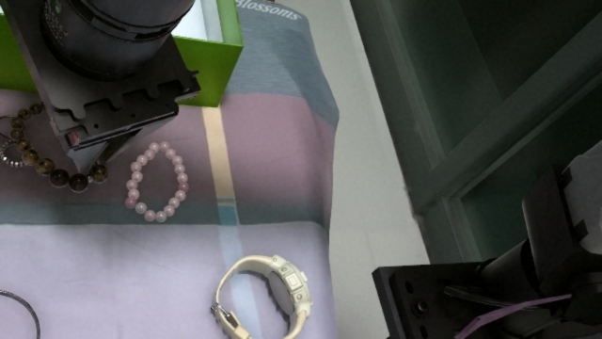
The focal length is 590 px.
[request] Jaw opening for the pink bead bracelet located at (151, 147) in mm?
[reply] Looks like 44 mm.
[request] Depth to the silver bangle, please. (in mm)
[reply] About 343 mm from the camera.
